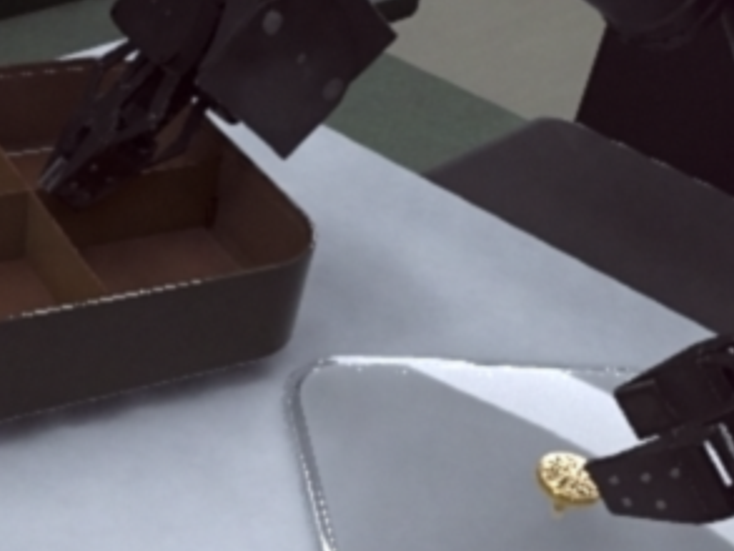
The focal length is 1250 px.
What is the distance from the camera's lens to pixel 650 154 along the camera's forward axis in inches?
55.87

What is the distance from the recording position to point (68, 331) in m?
0.594

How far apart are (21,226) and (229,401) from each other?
0.157 metres

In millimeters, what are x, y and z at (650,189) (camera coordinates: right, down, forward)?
(280, -86, 1307)

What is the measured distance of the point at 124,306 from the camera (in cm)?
60.5

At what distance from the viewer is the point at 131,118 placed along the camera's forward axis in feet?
2.261

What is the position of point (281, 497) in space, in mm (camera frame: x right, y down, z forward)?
(-43, 112, 630)

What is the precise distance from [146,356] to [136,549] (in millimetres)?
104

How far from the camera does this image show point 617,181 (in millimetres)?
1307

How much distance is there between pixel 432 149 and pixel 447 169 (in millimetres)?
1035

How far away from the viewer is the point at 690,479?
532mm

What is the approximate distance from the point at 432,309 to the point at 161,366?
21.3 cm

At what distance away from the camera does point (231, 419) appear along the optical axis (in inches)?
26.43

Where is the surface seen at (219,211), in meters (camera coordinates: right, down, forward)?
(-0.092, -0.040, 0.773)

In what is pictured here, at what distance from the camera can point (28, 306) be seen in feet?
2.224

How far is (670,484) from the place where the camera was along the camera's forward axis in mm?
537

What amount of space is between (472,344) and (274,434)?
0.527ft

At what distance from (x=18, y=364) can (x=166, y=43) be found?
0.191 meters
